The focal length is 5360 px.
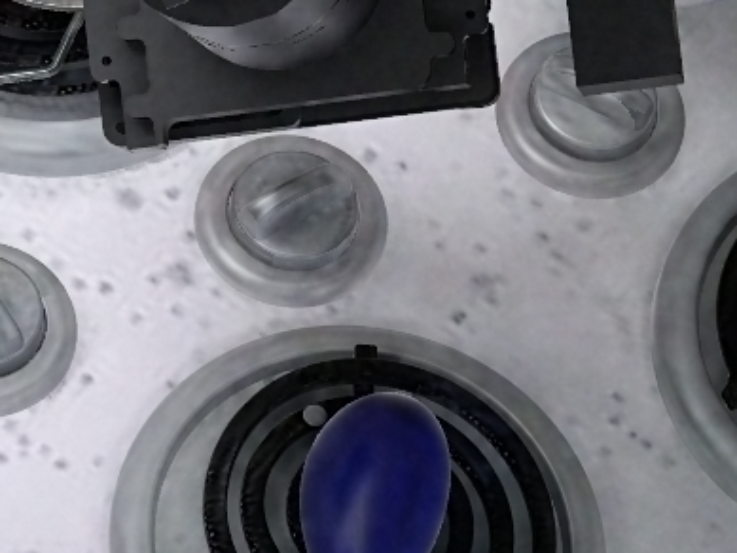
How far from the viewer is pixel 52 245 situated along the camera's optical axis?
148.4cm

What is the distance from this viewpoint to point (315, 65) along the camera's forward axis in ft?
4.371

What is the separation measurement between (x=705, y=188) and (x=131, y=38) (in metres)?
0.242

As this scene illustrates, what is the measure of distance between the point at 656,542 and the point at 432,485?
0.278 feet

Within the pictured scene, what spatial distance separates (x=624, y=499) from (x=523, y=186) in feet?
0.332

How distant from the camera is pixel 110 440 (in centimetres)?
145.6

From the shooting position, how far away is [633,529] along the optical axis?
1.463 meters

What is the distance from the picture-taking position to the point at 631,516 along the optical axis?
1465 mm

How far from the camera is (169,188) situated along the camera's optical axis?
1.498 meters

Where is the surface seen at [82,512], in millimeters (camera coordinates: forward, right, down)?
(1444, -77, 64)

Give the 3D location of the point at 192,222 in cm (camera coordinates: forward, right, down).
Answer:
(149.4, -4.9, -1.5)

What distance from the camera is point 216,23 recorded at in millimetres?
1232

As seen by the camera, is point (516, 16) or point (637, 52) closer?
point (637, 52)

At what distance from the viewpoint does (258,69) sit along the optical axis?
4.375 ft

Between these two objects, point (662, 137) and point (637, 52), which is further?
point (662, 137)

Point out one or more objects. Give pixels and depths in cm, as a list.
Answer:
- purple eggplant [368,489]: 139.7 cm

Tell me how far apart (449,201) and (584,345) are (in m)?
0.058
